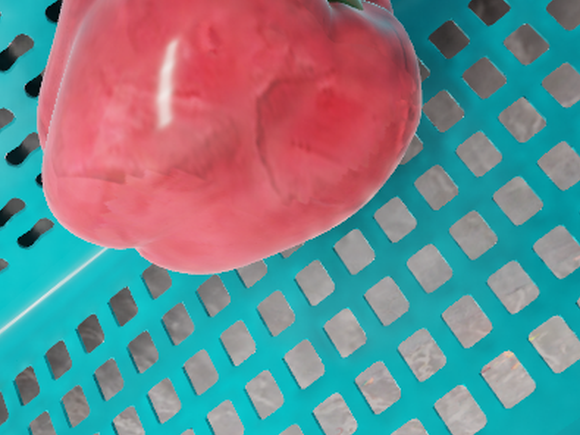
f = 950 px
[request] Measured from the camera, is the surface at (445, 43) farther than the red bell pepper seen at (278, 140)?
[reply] Yep
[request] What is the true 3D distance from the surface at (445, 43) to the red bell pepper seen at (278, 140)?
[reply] Roughly 9.0 cm.
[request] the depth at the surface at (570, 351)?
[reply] Roughly 32.8 cm from the viewpoint.
